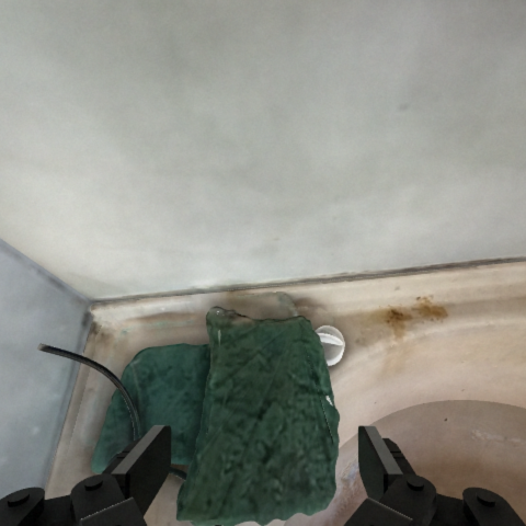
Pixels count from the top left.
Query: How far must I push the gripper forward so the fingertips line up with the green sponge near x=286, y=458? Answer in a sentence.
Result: The along-axis distance from the fingertips to the green sponge near x=286, y=458 works out to 0.5 inches.
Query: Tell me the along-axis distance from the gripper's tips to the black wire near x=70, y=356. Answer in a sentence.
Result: Ignoring sideways offset, the black wire near x=70, y=356 is ahead of the fingertips along the tool axis by 0.4 inches.
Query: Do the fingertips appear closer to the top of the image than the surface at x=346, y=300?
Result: No.
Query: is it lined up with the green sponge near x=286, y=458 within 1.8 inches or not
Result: Yes.
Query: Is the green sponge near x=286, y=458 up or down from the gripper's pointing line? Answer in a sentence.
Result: In the tool frame, pointing straight at the green sponge near x=286, y=458 requires the gripper to move down.
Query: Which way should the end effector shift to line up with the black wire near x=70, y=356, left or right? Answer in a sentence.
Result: With the gripper as reference, the black wire near x=70, y=356 sits to the left.
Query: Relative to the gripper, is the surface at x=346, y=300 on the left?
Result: No.
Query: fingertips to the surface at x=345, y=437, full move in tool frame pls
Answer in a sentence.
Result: The hand-frame displacement from the fingertips to the surface at x=345, y=437 is 2.6 inches right, 2.9 inches down and 5.8 inches forward.
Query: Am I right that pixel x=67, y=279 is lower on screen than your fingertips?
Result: No.
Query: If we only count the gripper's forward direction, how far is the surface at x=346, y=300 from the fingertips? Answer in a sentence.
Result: To be level with the surface at x=346, y=300, the gripper must still advance 3.3 inches.
